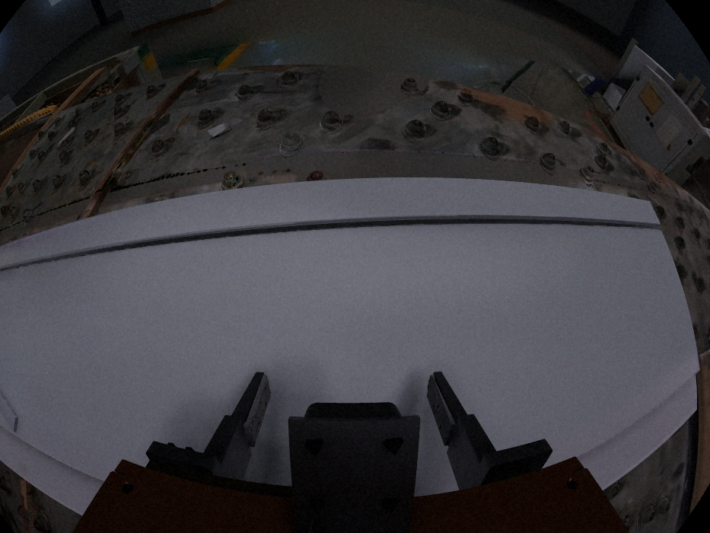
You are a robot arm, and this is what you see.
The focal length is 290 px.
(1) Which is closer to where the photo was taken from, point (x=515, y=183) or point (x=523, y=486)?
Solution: Pretty sure it's point (x=523, y=486).
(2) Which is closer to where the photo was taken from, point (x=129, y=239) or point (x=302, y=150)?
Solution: Pretty sure it's point (x=129, y=239).
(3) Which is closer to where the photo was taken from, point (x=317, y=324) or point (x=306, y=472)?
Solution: Pretty sure it's point (x=306, y=472).
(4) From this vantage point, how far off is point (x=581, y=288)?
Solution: It's about 7.7 inches away.
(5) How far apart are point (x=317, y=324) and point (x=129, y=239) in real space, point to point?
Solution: They're about 7.2 inches apart.
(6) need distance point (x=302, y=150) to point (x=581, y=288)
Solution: I get 12.7 inches.
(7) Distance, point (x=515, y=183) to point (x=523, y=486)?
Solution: I get 9.7 inches.
